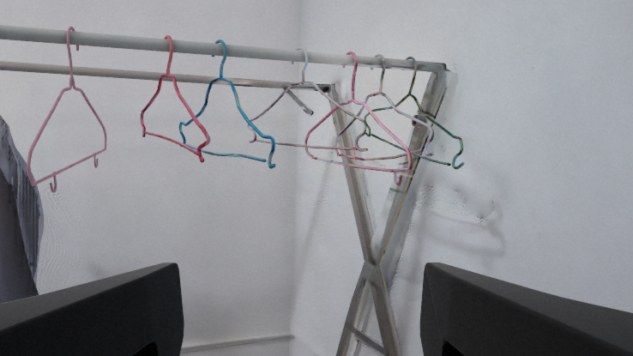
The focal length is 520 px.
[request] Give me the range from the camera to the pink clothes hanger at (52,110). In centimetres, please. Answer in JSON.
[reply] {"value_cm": 70.5}
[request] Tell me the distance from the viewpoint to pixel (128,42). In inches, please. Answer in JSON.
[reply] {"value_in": 32.6}
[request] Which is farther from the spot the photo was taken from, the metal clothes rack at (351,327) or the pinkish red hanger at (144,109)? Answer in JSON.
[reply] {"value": "metal clothes rack"}
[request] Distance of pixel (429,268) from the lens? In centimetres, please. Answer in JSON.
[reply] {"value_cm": 8.4}
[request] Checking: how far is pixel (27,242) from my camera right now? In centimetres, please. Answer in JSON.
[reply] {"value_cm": 74.1}
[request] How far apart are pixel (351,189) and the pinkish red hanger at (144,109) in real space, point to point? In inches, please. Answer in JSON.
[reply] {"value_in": 25.3}
